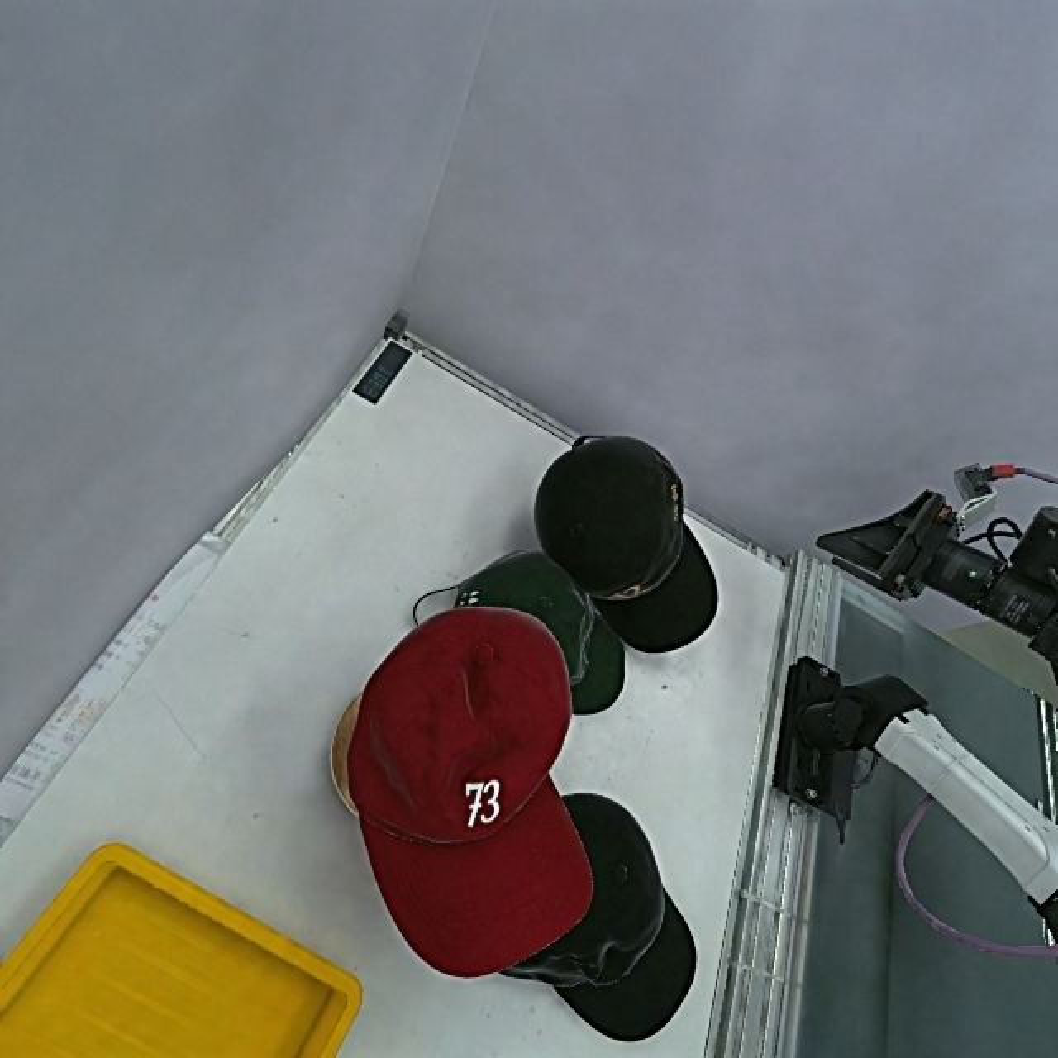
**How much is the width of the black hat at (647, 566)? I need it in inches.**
Approximately 6.2 in

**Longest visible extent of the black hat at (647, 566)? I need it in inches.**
Approximately 10.8 in

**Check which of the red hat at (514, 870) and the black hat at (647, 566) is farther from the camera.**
The black hat

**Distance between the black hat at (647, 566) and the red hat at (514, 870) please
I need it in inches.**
Approximately 13.0 in

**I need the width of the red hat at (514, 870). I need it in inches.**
Approximately 6.3 in

